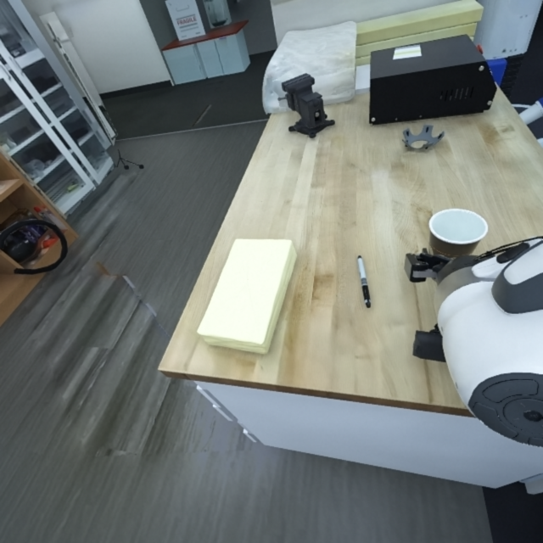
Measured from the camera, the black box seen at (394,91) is 91 centimetres away.
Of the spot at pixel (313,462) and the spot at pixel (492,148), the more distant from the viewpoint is the spot at pixel (313,462).
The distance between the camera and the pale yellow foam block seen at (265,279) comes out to 60 centimetres.
